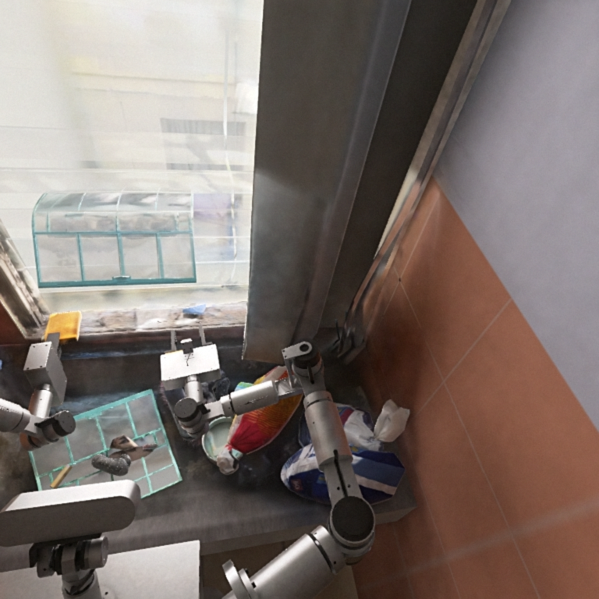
> Could you tell me how far apart the tall grey column @ (x=300, y=215) and the blue printed bag @ (x=369, y=437) really are? Tell me briefly.
Best guess: 61.3 centimetres.
> depth of the translucent gridded panel @ (x=134, y=236)
Tell me briefly.
Looks like 90.0 centimetres.
> Checking: how far is the surface at (x=44, y=210) from the translucent gridded panel @ (x=134, y=236)? Tell me briefly.
That's roughly 18.9 centimetres.
> Tell me the distance from the camera to the tall grey column @ (x=300, y=215). Tell me briefly.
About 79.0 centimetres.
> which one is more distant the surface at (x=37, y=473) or the surface at (x=44, y=210)
Tell me briefly.
It would be the surface at (x=37, y=473).
> what depth is the blue printed bag @ (x=369, y=437) at
Tell me briefly.
105.3 centimetres or so.
